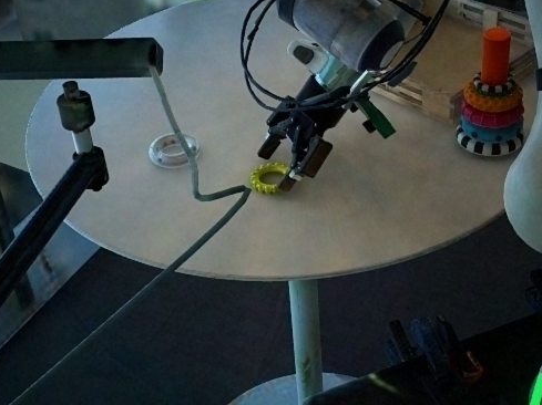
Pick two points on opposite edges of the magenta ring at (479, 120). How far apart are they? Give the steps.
Actual span ≈ 8.9 cm
Edges: (462, 113), (521, 114)
Span in pixels = √((521 - 462)² + (114 - 113)²) = 59 px
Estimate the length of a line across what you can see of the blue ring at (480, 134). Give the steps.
Actual span ≈ 9.0 cm
Edges: (462, 128), (521, 128)
Span in pixels = 521 - 462 = 59 px
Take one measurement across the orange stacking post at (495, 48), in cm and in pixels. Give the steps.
Actual span ≈ 8.7 cm
Edges: (493, 86), (497, 27)
Span in pixels = √((497 - 493)² + (86 - 27)²) = 59 px
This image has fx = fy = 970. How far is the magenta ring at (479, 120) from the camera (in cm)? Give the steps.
Distance from the camera = focal length × actual span / span in pixels = 970 × 8.9 / 59 = 146.3 cm
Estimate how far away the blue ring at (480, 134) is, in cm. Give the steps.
Distance from the camera = focal length × actual span / span in pixels = 970 × 9.0 / 59 = 148.0 cm
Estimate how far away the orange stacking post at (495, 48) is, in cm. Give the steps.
Distance from the camera = focal length × actual span / span in pixels = 970 × 8.7 / 59 = 143.0 cm
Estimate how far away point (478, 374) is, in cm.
119.8
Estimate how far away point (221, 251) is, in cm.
137.1
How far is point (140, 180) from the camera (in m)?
1.52
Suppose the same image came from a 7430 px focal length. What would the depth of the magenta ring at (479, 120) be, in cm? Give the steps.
Distance from the camera = focal length × actual span / span in pixels = 7430 × 8.9 / 59 = 1120.8 cm
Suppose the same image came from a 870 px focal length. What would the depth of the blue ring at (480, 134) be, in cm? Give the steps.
Distance from the camera = focal length × actual span / span in pixels = 870 × 9.0 / 59 = 132.7 cm
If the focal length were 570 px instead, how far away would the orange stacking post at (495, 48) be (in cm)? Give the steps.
Distance from the camera = focal length × actual span / span in pixels = 570 × 8.7 / 59 = 84.1 cm
